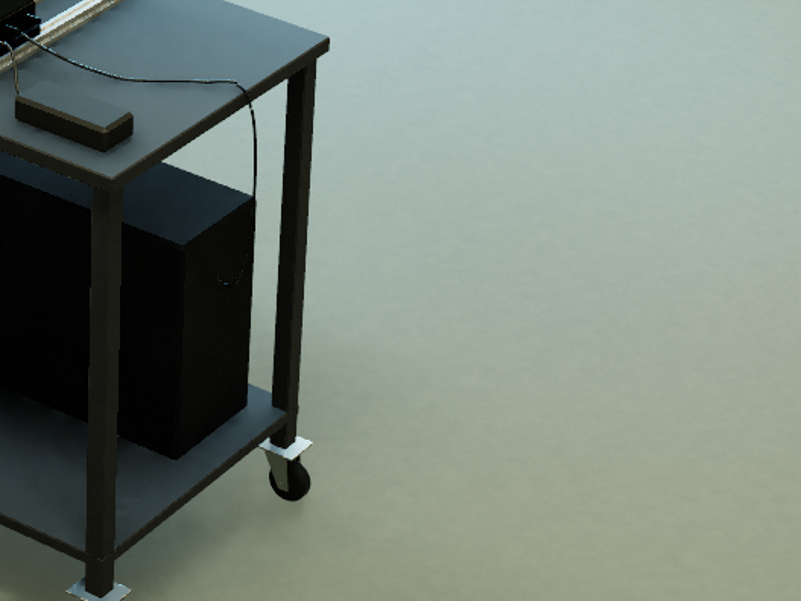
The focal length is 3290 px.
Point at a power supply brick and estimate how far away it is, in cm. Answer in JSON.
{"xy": [67, 111], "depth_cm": 394.7}
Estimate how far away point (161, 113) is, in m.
4.028
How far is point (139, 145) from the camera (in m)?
3.955
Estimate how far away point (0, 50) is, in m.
4.070
